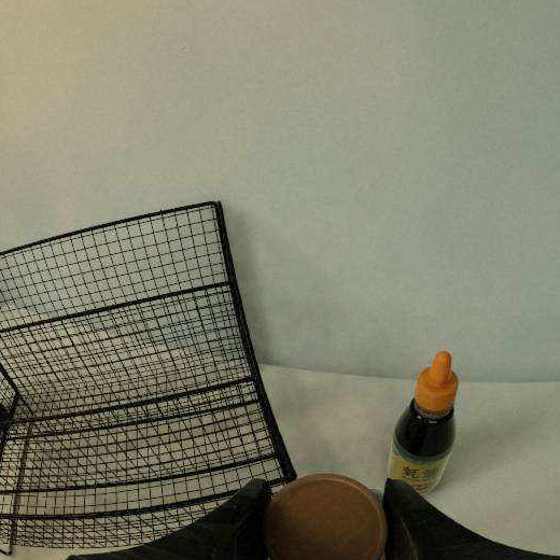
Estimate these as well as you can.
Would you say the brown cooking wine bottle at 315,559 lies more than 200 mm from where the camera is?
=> no
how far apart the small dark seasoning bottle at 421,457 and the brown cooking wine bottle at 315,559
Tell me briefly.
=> They're about 220 mm apart.
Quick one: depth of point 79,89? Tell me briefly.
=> Point 79,89 sits about 346 mm away.
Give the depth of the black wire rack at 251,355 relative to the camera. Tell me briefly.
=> Estimated at 269 mm.
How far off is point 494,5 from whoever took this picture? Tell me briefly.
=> It's roughly 188 mm from the lens.
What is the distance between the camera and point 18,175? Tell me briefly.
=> Roughly 457 mm from the viewpoint.
